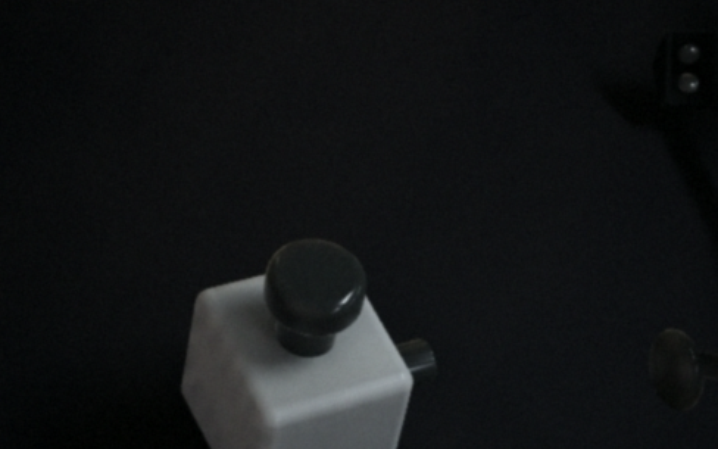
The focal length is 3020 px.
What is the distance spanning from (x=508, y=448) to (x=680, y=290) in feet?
0.442

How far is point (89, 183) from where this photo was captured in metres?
1.425

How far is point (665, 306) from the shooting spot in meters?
1.428

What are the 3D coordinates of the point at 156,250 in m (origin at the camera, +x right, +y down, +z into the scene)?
(-0.094, 0.012, 1.403)

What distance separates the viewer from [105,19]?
1.496 meters

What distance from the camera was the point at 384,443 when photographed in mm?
1291

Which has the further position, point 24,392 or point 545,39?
point 545,39

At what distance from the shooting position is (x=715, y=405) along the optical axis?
4.569 feet

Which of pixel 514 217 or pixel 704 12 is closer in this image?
pixel 514 217

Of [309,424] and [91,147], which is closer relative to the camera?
[309,424]

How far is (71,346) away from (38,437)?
0.054 m

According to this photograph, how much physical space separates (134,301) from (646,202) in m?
0.262

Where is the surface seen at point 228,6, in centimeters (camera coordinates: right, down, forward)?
(-6.5, -10.9, 151.5)

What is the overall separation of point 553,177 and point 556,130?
3.2cm

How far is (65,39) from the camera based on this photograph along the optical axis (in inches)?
58.42

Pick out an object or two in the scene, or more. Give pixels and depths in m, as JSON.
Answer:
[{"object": "emergency stop box", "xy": [317, 374], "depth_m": 1.259}]

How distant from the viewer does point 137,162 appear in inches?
56.60

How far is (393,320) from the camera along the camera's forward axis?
139.7cm
